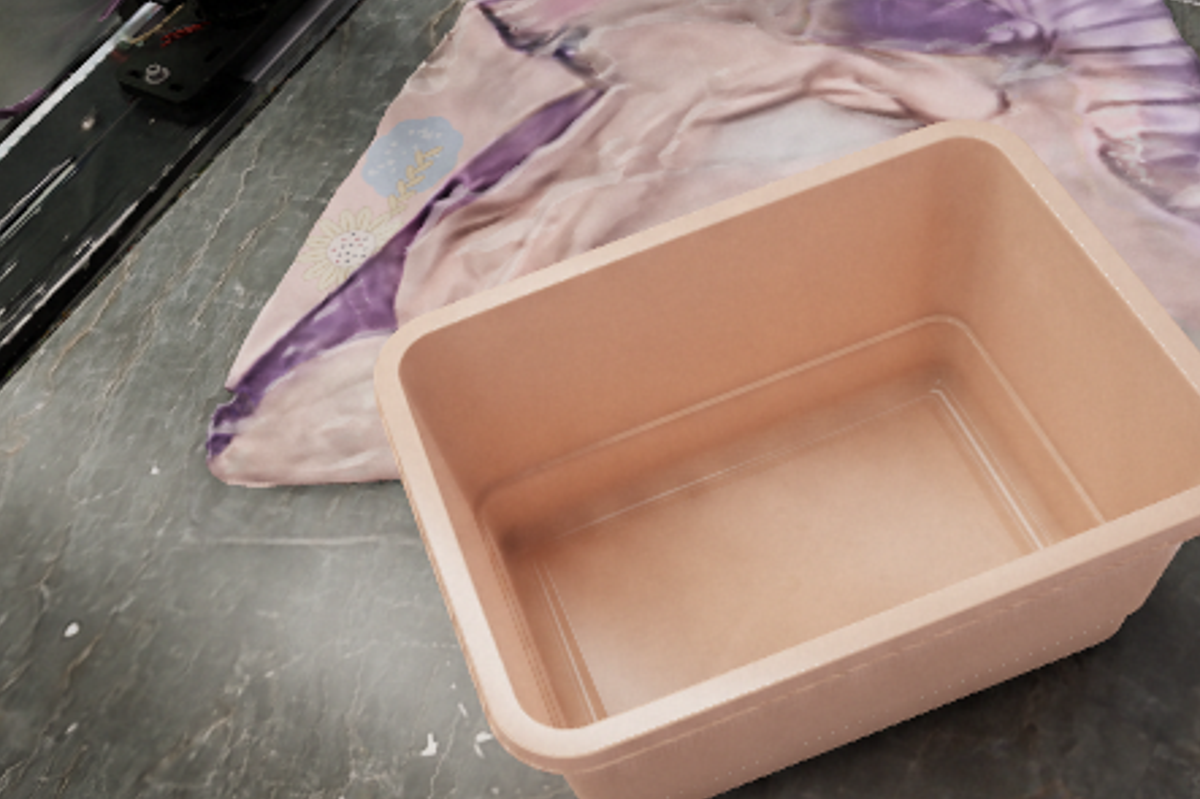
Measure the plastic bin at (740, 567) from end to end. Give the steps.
Actual size ~ 29.4 cm
Edges: (446, 603), (1170, 317)
Size in the image = sqrt((1170 - 446)**2 + (603 - 317)**2) = 778 px
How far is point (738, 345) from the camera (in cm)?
65.7
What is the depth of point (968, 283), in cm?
65.9
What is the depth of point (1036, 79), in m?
0.81
